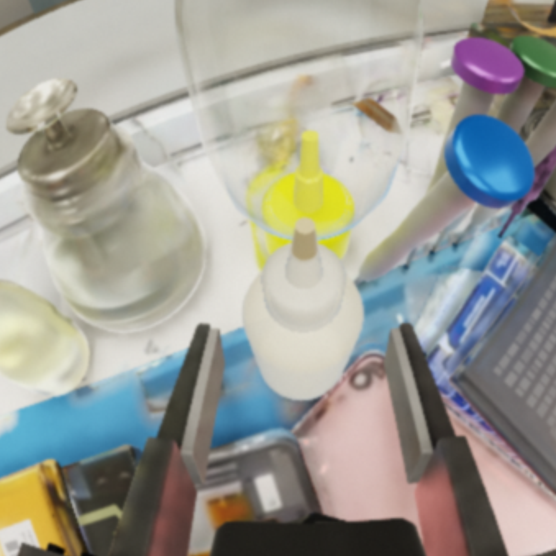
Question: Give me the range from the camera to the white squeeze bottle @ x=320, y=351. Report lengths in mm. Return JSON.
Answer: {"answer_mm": 108}

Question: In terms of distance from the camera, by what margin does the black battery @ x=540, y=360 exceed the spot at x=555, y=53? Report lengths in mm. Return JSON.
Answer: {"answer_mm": 57}

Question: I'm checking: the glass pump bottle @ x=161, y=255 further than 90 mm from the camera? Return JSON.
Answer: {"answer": true}

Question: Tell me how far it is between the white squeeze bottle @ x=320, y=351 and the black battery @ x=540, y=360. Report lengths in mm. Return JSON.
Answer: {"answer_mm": 98}

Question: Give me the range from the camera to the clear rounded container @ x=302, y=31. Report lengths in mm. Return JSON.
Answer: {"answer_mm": 76}

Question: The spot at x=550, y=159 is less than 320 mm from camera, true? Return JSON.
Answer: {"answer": true}

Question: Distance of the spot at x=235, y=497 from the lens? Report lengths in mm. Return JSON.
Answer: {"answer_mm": 129}

